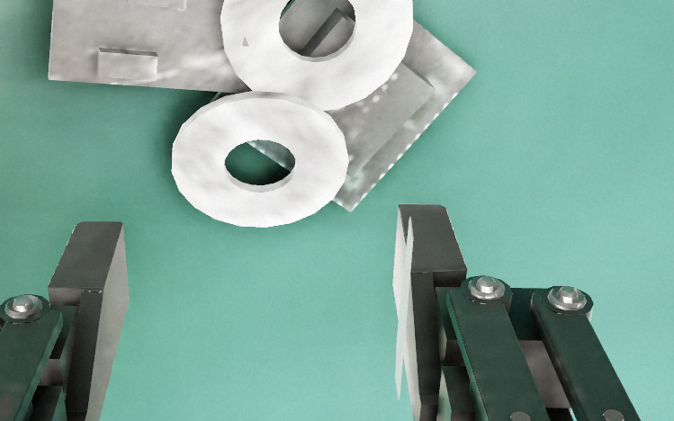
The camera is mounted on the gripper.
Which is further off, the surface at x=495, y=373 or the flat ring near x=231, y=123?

The flat ring near x=231, y=123.

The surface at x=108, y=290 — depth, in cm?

14.5 centimetres.

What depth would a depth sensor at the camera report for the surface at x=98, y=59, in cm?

17.1 centimetres.

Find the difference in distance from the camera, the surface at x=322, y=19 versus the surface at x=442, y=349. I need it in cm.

5.4 centimetres.

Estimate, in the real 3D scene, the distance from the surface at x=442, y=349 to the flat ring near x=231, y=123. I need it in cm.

7.1 centimetres.

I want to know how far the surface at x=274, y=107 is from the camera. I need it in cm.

18.1 centimetres.

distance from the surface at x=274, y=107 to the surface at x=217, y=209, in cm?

2.8 centimetres.

